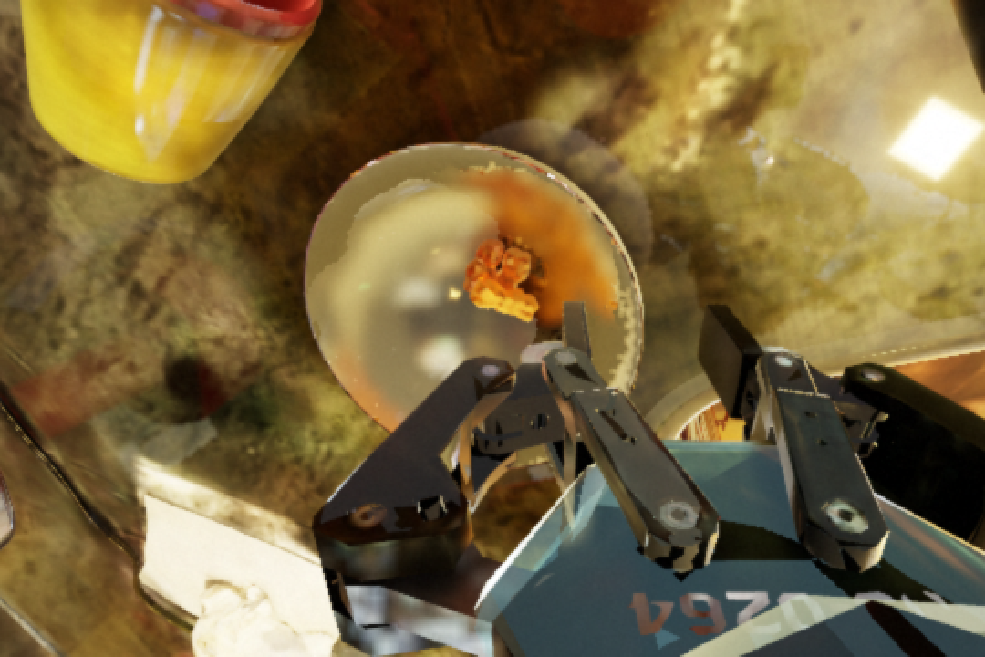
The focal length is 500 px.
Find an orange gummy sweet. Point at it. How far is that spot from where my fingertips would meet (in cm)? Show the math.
Where the fingertips would meet: pixel (640, 327), depth: about 17.3 cm
Orange gummy sweet: pixel (518, 307), depth: about 21.4 cm
Ahead = object depth - fingertip depth = 21.4 - 17.3 = 4.1 cm
Right of the fingertips: about -4.4 cm
Down from the fingertips: about -0.9 cm
Distance = sqrt(ahead^2 + right^2 + down^2) = sqrt(4.1^2 + (-4.4)^2 + (-0.9)^2) = 6.1 cm
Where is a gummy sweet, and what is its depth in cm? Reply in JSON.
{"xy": [484, 263], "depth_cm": 21.3}
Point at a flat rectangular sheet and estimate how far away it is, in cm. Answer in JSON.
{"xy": [289, 583], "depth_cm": 36.1}
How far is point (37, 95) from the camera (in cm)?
16.8
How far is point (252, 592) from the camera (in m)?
0.363
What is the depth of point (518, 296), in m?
0.213
